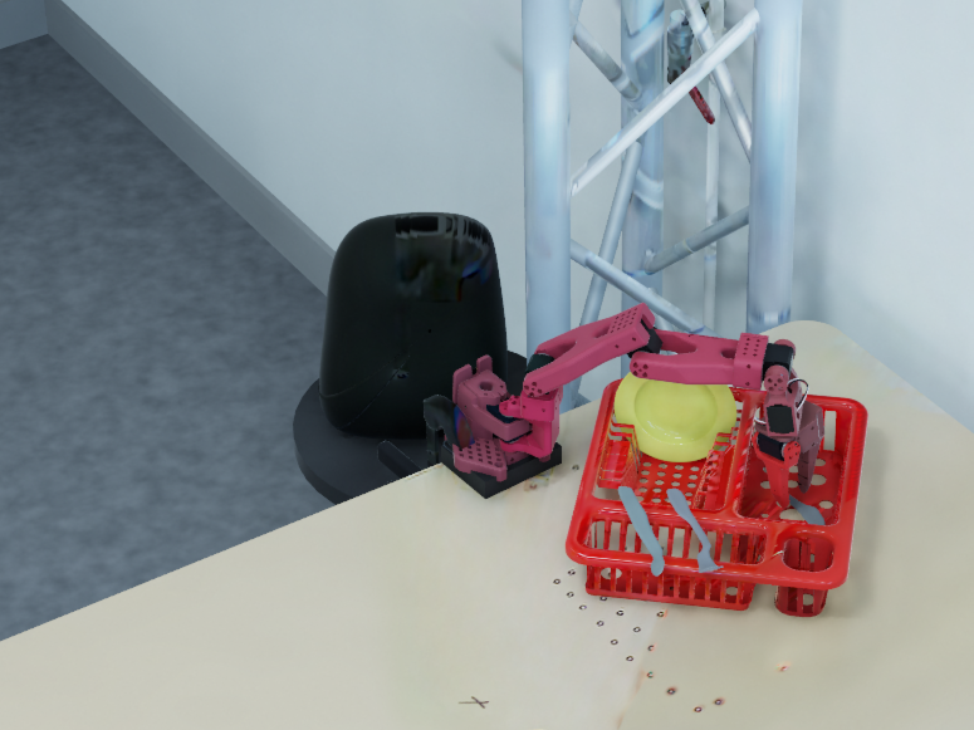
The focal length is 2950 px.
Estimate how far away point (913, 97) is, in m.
3.138
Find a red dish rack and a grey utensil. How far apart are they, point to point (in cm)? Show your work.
Red dish rack: pixel (794, 569), depth ≈ 284.9 cm
Grey utensil: pixel (631, 509), depth ≈ 293.0 cm
Gap in the image plane ≈ 15.9 cm
Depth gap = 293.0 − 284.9 = 8.1 cm
Total distance = √(gap in the image plane² + depth gap²) = √(15.9² + 8.1²) = 17.8 cm
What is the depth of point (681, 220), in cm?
364.8
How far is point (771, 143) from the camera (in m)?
3.184
